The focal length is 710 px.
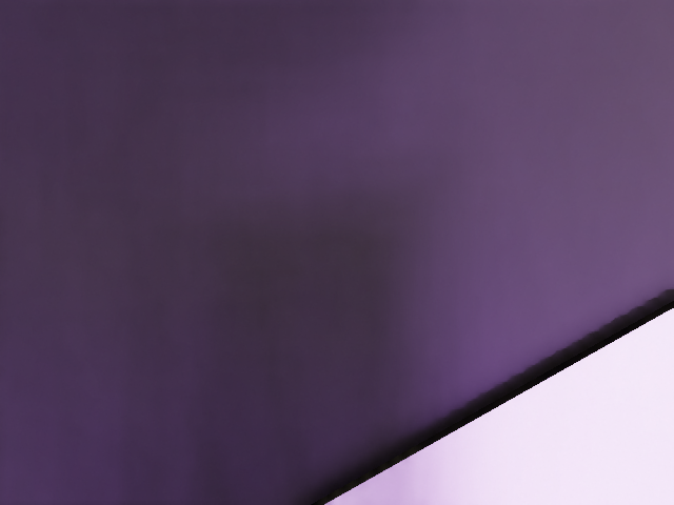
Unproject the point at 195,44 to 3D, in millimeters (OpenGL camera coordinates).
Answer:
(-32, 47, -161)

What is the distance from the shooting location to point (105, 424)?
154mm

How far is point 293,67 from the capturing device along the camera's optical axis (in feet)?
0.53

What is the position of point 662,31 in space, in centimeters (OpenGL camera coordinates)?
(7.8, 5.3, -17.0)

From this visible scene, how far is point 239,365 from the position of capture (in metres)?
0.16

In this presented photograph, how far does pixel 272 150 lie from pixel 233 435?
0.06m

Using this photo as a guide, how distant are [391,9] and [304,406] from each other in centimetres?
9.3

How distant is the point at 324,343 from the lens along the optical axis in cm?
15.8

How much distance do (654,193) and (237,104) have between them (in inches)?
3.93

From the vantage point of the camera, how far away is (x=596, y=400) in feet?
0.50

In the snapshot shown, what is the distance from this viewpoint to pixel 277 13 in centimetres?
16.2

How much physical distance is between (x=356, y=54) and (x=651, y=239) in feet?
0.27

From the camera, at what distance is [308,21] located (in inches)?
6.40

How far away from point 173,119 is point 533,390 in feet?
0.33

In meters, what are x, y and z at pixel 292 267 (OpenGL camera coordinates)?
(-0.010, -0.003, -0.160)

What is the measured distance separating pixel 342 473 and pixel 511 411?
39mm

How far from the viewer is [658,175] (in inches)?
6.57

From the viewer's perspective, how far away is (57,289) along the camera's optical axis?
0.16m
